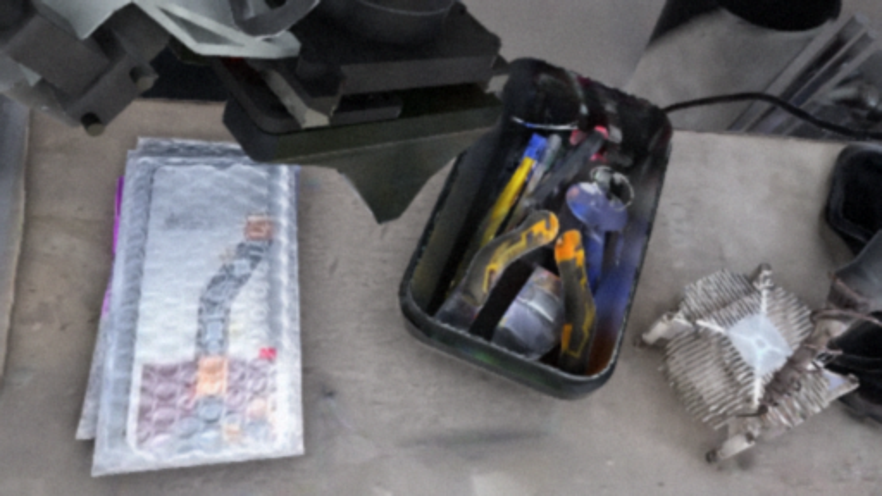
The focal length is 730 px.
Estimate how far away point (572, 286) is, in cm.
39.2
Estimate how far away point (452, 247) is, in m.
0.426
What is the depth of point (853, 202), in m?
0.470
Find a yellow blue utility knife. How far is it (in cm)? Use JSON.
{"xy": [490, 219], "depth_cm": 42.6}
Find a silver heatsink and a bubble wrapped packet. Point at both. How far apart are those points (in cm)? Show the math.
Silver heatsink: at (727, 316), depth ≈ 38.5 cm
Bubble wrapped packet: at (188, 286), depth ≈ 36.3 cm
Offset across the image ≈ 27.9 cm
Depth offset = 38.5 - 36.3 = 2.2 cm
Straight-line distance = √(offset across the image² + depth offset²) = √(27.9² + 2.2²) = 28.0 cm
